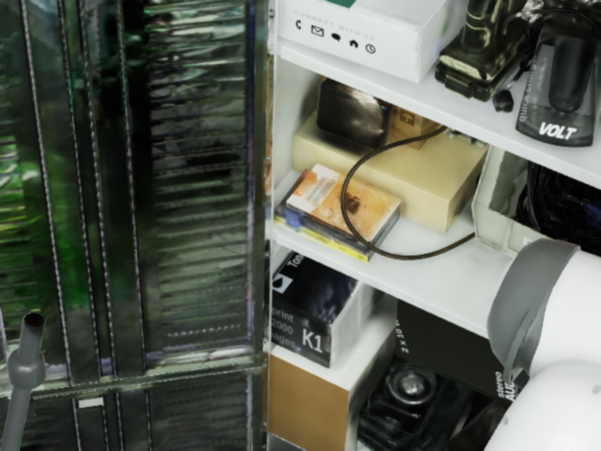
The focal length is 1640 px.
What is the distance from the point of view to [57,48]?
1768mm

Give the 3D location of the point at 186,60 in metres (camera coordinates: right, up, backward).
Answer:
(-0.128, 0.185, -1.842)

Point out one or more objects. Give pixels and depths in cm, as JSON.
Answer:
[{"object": "flat package", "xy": [297, 225], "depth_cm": 210.2}, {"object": "black tool accessory", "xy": [566, 99], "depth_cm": 179.2}]

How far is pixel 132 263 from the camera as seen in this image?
204.6 centimetres

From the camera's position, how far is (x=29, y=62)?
5.893ft

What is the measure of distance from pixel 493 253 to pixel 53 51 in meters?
0.65

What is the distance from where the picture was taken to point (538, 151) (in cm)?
177.5

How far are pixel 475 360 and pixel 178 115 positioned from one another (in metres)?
0.56

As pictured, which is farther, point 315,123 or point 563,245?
point 315,123

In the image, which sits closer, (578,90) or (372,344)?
(578,90)

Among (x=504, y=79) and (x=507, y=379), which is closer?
(x=507, y=379)

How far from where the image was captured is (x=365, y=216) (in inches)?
82.43

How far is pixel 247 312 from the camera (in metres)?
2.19

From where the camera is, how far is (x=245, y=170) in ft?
6.53

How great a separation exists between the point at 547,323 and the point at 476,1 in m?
0.62

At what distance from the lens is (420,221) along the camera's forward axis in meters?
2.13

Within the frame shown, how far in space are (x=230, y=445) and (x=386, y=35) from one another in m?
0.84

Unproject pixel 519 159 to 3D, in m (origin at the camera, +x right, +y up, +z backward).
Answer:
(0.275, 0.083, -2.062)
